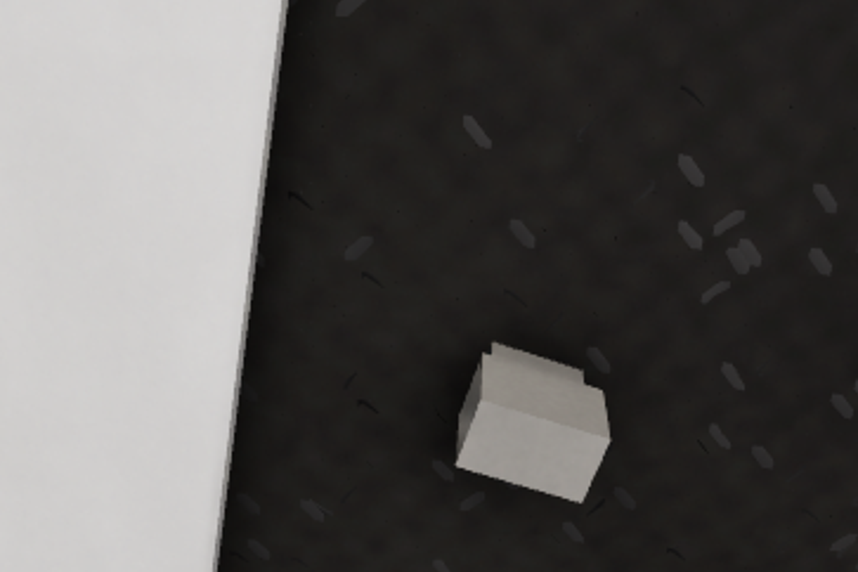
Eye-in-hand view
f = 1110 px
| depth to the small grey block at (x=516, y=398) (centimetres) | 17 |
